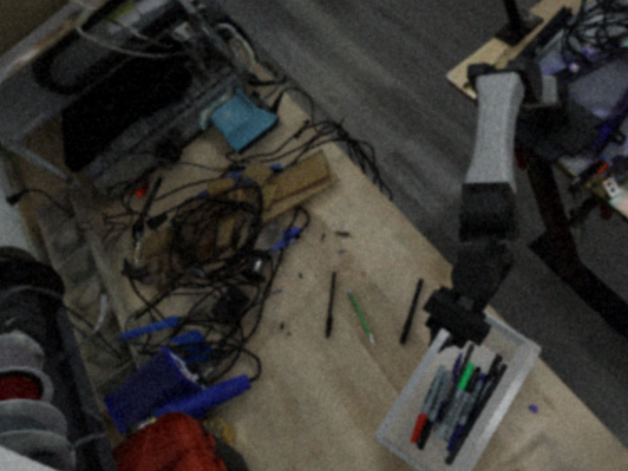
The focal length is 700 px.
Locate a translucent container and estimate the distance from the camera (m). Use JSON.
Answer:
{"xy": [478, 438], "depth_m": 1.045}

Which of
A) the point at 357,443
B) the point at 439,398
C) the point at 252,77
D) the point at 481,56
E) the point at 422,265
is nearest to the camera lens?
the point at 439,398

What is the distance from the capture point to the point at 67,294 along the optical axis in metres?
1.70

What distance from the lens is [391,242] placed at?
4.728 feet

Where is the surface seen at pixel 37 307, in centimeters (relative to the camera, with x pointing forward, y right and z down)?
(110.3, -42.4, 11.0)

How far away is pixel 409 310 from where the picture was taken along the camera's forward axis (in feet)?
4.38

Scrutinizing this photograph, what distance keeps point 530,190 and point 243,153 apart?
46.65 inches

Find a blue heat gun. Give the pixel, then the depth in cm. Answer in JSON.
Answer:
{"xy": [195, 403], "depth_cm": 129.3}

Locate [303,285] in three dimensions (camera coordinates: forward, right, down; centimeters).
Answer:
(147.6, -2.0, 10.5)

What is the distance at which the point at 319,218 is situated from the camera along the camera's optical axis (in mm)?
1562

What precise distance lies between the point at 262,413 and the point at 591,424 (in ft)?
1.96

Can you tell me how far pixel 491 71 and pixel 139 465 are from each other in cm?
83.5

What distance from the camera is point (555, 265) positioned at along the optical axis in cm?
218.6

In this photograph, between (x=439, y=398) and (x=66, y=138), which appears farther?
(x=66, y=138)

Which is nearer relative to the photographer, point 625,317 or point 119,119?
point 119,119

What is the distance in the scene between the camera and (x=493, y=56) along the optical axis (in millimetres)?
1635

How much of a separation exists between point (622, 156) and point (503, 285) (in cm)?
107.2

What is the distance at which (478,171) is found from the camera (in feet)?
3.23

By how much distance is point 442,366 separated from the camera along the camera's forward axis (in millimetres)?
1177
